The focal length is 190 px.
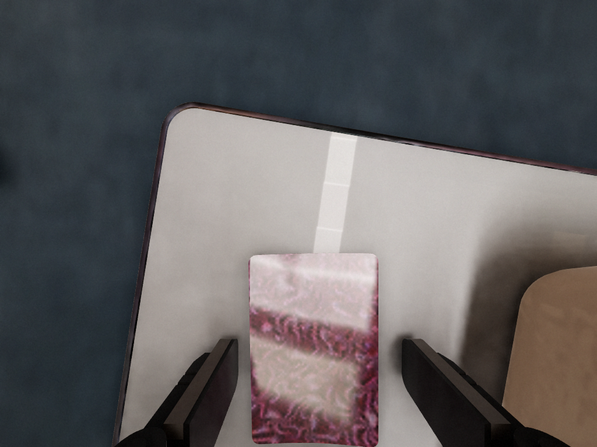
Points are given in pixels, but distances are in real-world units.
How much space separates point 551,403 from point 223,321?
129 mm

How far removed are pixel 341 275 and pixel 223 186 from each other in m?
0.067

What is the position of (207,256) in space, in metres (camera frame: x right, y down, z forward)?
(-0.041, 0.015, 0.087)

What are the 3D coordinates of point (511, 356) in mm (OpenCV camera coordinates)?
(97, 61, 86)

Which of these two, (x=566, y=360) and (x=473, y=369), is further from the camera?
(x=473, y=369)

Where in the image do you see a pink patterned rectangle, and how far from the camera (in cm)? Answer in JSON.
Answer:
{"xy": [326, 307], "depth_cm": 8.6}

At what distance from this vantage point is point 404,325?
87 mm

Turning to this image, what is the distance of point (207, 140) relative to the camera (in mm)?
86

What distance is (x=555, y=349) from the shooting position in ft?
0.231

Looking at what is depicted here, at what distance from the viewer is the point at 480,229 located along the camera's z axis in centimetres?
8.6

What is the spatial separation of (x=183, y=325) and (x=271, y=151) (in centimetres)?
9.0

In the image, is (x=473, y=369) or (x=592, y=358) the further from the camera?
(x=473, y=369)

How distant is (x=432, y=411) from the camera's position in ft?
0.214

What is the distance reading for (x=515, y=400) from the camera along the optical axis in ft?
0.265

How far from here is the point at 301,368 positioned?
8.6 cm

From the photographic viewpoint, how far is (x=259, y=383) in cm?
8.5

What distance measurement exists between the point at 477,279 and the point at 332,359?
7.6 centimetres
